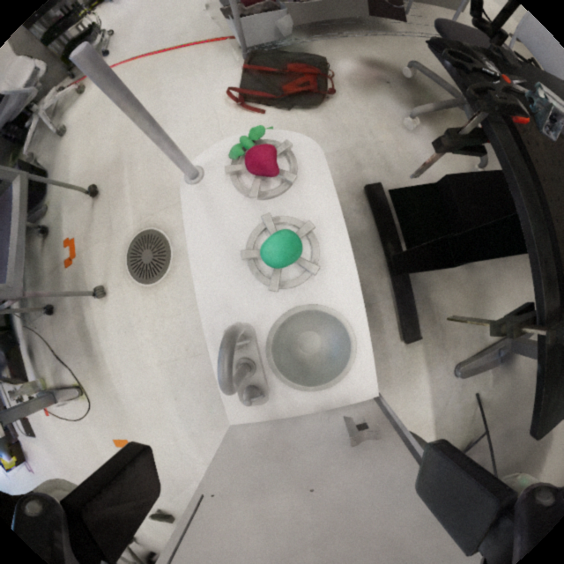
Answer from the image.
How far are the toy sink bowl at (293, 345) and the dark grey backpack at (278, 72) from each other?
112.3 cm.

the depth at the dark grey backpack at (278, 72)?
85.8 cm.

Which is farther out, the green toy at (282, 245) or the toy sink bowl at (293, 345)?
The toy sink bowl.

